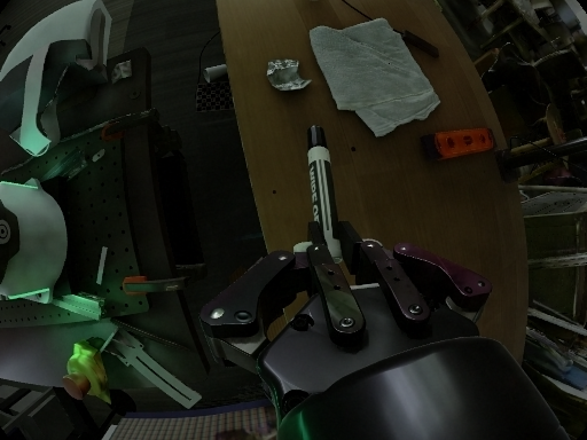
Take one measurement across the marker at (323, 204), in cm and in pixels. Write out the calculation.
Actual size ≈ 1.6 cm
Opposite edges: (313, 206), (335, 203)
Size in the image = √((335 − 313)² + (206 − 203)²) = 22 px
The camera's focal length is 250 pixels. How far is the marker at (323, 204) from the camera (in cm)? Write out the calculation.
Depth = focal length × actual size / size in the image = 250 × 1.6 / 22 = 18.2 cm
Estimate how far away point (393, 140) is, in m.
0.35
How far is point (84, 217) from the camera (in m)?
0.28
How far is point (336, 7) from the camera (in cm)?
35.6
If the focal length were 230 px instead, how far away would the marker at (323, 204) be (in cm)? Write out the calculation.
Depth = focal length × actual size / size in the image = 230 × 1.6 / 22 = 16.7 cm
